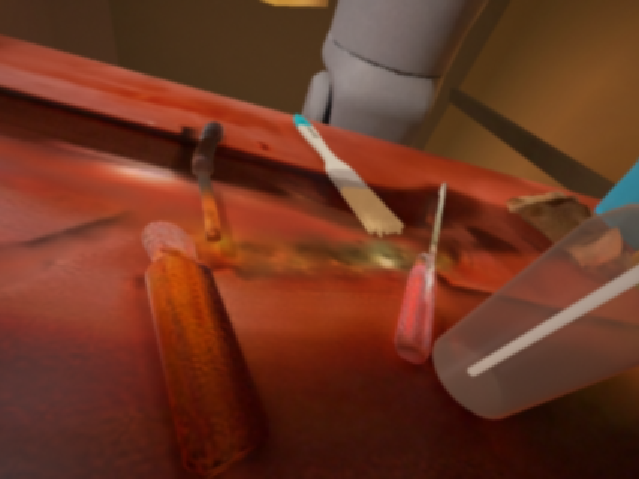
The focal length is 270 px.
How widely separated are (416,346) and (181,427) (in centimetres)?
8.4

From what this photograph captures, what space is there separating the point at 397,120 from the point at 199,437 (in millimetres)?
513

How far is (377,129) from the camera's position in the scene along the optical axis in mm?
489

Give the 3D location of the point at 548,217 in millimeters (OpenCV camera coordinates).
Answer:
(184, -18, 235)

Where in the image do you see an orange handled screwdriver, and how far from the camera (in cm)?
(186,333), 7.8 cm

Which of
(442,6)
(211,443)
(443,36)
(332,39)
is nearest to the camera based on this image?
(211,443)

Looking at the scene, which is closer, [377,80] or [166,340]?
[166,340]

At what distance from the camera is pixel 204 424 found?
6.5 cm

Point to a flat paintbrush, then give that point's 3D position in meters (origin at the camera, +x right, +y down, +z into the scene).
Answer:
(341,177), at (0.016, -0.046, 0.198)

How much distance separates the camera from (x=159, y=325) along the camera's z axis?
0.08 m

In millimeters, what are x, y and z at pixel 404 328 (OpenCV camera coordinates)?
(34, 36, 113)

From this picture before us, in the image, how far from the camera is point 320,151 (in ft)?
0.75

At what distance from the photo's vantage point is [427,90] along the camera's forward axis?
461mm

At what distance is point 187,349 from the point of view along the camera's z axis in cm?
7.5

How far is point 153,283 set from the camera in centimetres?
8.7

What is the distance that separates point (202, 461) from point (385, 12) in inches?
19.97

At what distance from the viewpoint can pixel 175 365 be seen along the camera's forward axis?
0.07m

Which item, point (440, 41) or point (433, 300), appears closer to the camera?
point (433, 300)

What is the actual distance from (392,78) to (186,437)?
50.2cm
